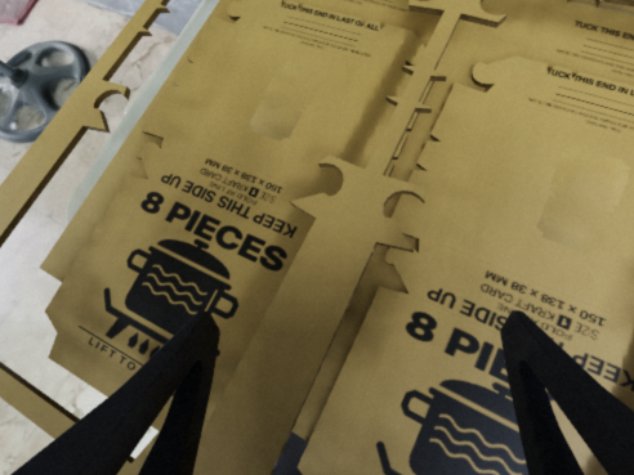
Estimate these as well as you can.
Approach-axis distance from fingertips to pixel <563, 218>, please. [millimeters] Just the number.
114
how far sideways is pixel <371, 411> from the tool tip
[millimeters] Just the number. Positive means right.
+9
Does aligning the hand with pixel <496, 147> involve moving right?
yes
From where this photo was taken, how far away is pixel <371, 411> (millimeters)? Just the number.
218
Looking down the gripper's axis, how far ahead of the tips is pixel <496, 147> (millimeters)? Just the number.
168
